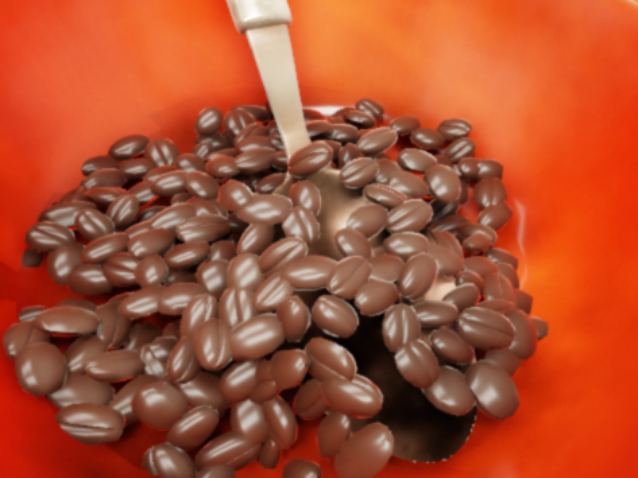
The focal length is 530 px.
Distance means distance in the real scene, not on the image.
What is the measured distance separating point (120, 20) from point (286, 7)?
44 mm

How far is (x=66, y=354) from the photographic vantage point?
0.098 meters

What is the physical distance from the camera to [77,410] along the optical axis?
0.090 metres

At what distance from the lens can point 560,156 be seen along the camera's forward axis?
0.120 m

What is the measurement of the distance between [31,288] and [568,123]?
0.397 feet

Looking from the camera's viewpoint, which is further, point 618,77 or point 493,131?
point 493,131

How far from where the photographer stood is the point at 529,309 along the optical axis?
0.361ft

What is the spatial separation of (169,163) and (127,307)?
43 millimetres

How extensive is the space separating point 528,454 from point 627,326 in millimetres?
29

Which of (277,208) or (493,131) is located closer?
(277,208)

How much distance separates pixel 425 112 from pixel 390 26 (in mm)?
25

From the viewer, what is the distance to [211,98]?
147 mm

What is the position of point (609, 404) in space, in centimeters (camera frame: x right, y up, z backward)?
(4.4, -2.5, -7.8)

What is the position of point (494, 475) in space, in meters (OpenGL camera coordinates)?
(0.027, -0.036, -0.080)

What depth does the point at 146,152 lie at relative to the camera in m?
0.131

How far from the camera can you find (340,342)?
103 millimetres

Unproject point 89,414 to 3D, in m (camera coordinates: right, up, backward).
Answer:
(-0.038, -0.029, -0.089)

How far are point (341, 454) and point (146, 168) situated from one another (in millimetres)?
82

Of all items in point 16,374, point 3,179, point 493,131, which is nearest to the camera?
point 16,374

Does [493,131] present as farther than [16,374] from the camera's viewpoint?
Yes

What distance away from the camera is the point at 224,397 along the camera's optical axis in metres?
0.093

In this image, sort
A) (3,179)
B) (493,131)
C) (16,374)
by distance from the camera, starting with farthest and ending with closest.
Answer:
1. (493,131)
2. (3,179)
3. (16,374)

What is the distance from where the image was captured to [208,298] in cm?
9.9
